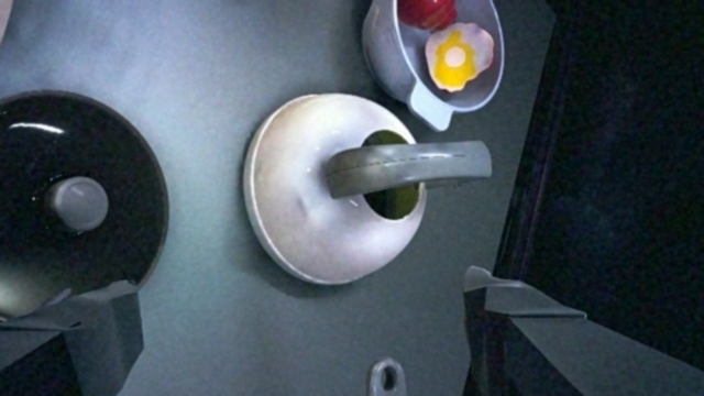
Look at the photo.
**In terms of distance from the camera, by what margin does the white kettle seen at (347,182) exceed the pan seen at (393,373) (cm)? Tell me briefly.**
Roughly 7.8 centimetres farther from the camera.

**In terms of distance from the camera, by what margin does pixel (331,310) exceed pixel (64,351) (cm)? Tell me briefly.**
Roughly 36.8 centimetres farther from the camera.

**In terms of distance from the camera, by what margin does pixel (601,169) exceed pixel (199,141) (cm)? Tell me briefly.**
Roughly 17.4 centimetres farther from the camera.

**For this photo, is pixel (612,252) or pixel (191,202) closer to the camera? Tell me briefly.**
I'd say pixel (191,202).

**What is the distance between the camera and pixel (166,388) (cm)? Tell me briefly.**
Roughly 40.0 centimetres from the viewpoint.

